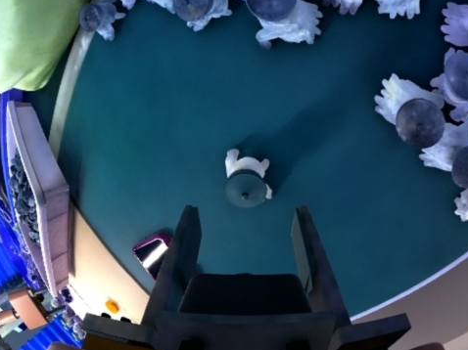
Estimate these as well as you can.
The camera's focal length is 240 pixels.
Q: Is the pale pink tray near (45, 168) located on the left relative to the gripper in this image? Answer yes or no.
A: yes
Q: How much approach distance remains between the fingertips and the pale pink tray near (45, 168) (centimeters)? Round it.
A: Looks like 15 cm.
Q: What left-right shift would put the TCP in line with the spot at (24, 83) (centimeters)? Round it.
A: About 35 cm to the left, I think.
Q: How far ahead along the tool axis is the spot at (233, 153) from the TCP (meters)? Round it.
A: I'd say 0.06 m.
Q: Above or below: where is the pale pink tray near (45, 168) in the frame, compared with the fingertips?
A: The pale pink tray near (45, 168) appears above the fingertips in the frame.
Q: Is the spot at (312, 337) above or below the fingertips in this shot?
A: The spot at (312, 337) appears below the fingertips in the shot.
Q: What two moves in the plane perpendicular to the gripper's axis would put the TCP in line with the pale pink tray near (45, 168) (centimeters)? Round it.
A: Move 30 cm to the left and 5 cm down.
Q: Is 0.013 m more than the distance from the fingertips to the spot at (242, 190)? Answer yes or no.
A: no
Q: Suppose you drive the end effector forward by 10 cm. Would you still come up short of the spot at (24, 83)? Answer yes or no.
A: yes
